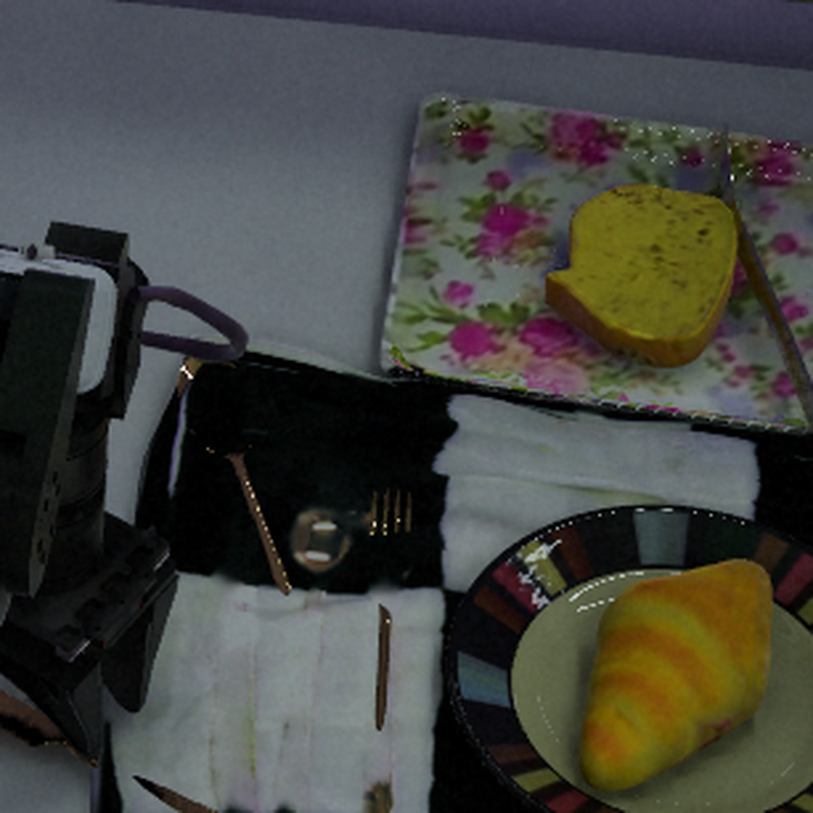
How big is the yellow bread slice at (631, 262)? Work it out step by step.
Actual size ≈ 8.9 cm
Opposite edges: (569, 236), (728, 304)
Apparent size = √((728 − 569)² + (304 − 236)²) = 173 px
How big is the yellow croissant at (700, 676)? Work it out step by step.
Actual size ≈ 8.4 cm
Opposite edges: (591, 670), (767, 680)
Apparent size = √((767 − 591)² + (680 − 670)²) = 176 px
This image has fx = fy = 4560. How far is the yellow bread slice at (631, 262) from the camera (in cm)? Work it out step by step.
Distance = focal length × actual size ÷ apparent size = 4560 × 8.9 ÷ 173 = 234.6 cm
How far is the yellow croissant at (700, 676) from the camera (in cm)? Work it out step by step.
Distance = focal length × actual size ÷ apparent size = 4560 × 8.4 ÷ 176 = 217.6 cm
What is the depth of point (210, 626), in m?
2.225
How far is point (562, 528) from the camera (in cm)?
224.8
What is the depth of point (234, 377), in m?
2.323
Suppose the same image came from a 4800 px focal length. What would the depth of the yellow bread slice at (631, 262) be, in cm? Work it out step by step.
Distance = focal length × actual size ÷ apparent size = 4800 × 8.9 ÷ 173 = 246.9 cm
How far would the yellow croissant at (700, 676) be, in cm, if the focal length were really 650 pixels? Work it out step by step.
Distance = focal length × actual size ÷ apparent size = 650 × 8.4 ÷ 176 = 31.0 cm
